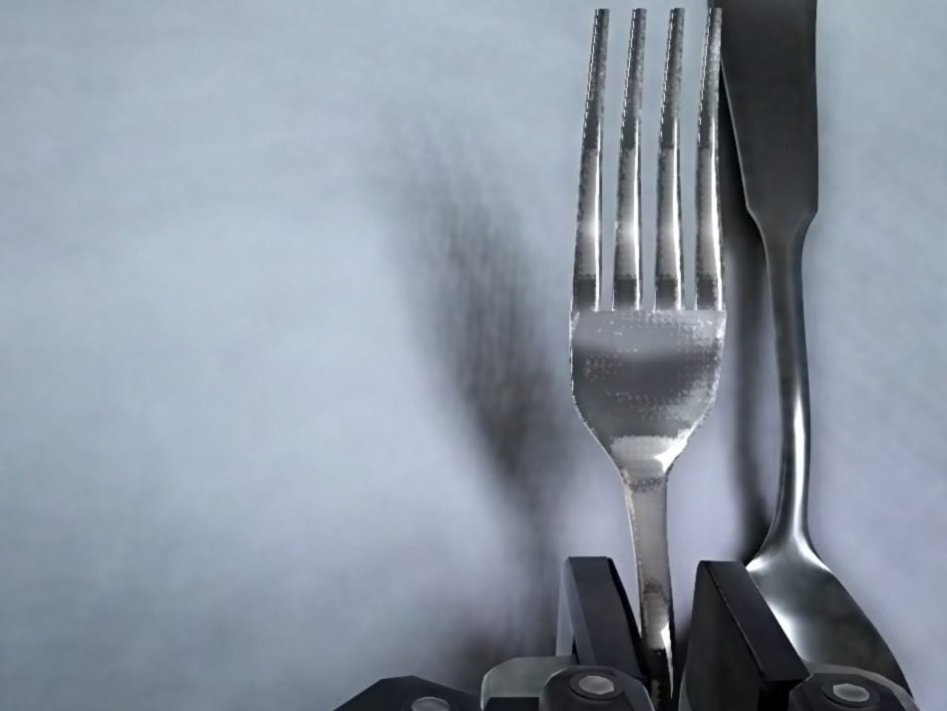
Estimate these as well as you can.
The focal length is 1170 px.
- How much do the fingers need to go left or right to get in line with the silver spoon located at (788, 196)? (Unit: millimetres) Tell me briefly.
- For the silver spoon located at (788, 196): 32 millimeters to the right.
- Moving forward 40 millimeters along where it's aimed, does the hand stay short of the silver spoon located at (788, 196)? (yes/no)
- yes
